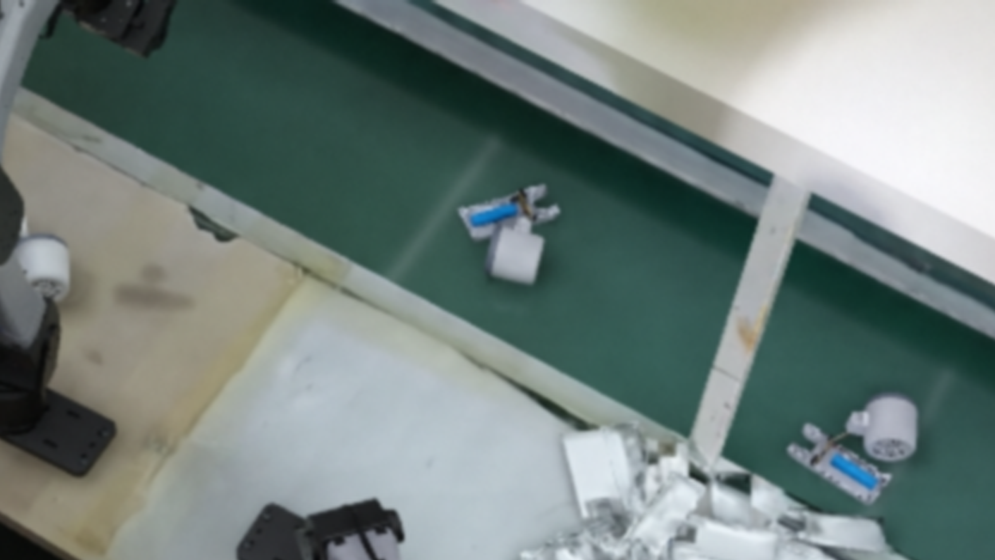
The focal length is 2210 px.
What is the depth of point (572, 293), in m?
2.399
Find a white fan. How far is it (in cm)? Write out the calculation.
Position in the image: (878, 422)
Endpoints: (847, 427), (915, 427)
Span in the image = 915 - 847 = 68 px
Real span ≈ 7.0 cm
Distance from the camera = focal length * real span / span in the image = 2210 * 7.0 / 68 = 227.5 cm
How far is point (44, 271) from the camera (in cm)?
224.4
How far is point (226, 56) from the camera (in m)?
2.512
